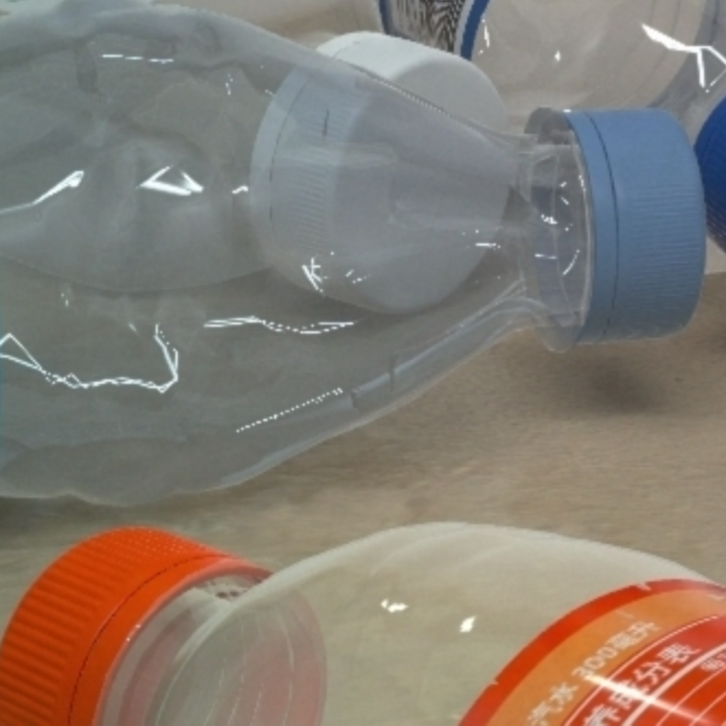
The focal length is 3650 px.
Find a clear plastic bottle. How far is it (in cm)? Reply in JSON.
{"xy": [303, 248], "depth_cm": 45.8}
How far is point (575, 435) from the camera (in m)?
0.500
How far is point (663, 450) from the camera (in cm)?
49.5
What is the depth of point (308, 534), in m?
0.468
